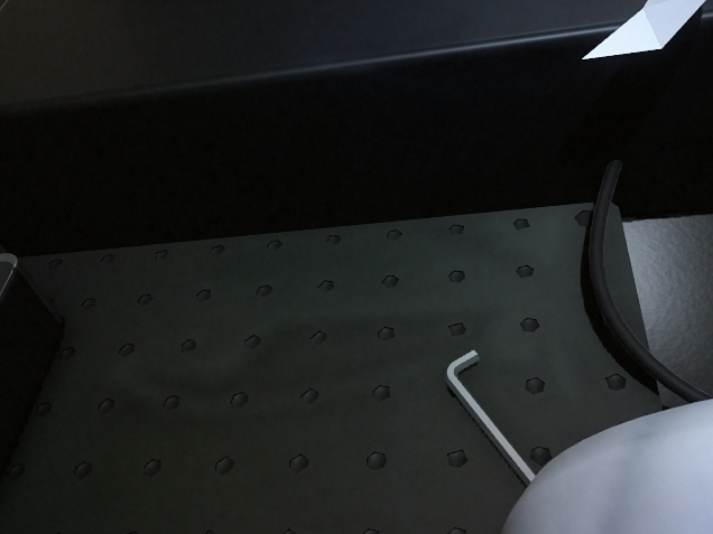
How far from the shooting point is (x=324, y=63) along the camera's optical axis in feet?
0.873

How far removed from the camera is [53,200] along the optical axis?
322 mm

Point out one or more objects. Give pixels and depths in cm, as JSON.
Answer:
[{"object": "thin gray bar", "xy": [508, 452], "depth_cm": 22.8}]

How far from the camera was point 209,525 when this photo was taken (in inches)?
9.34

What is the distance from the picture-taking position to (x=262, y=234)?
1.070ft

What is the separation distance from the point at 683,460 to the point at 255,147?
0.203 metres

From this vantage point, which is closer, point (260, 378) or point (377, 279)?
point (260, 378)

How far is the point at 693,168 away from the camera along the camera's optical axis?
0.283 meters

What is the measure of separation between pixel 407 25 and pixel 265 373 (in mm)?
135

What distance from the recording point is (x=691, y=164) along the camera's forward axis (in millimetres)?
281

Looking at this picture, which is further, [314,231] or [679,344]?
[314,231]

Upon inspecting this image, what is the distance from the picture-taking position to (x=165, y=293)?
1.027 feet

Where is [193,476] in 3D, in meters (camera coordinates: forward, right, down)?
(0.251, -0.053, 0.068)

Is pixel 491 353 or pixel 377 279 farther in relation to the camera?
pixel 377 279

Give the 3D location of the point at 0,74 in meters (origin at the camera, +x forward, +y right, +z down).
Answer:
(0.310, -0.143, -0.077)

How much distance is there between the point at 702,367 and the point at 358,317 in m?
0.120

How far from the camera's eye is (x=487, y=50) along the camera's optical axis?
255 mm
